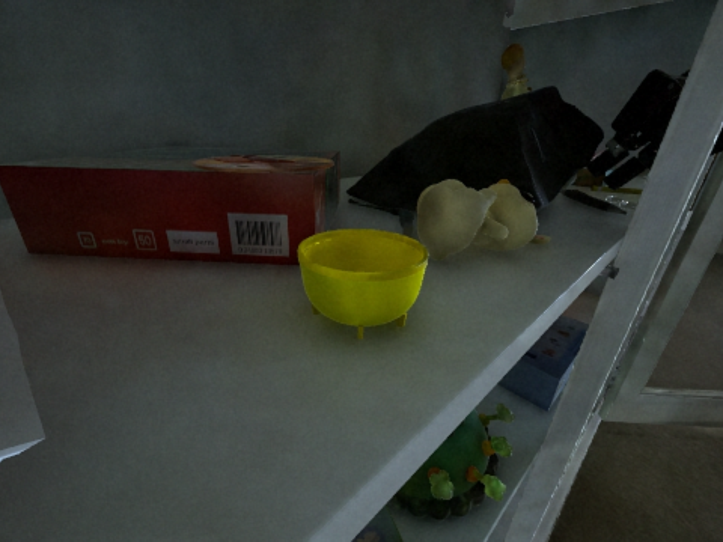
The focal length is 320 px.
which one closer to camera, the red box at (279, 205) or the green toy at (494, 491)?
the red box
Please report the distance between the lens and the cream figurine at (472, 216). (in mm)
roughly 200 mm
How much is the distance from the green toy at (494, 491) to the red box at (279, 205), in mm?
roughly 335 mm
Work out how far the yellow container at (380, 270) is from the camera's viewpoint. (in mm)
roughly 176 mm
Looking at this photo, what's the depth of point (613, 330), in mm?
roughly 326 mm
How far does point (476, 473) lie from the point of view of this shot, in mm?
roughly 343 mm
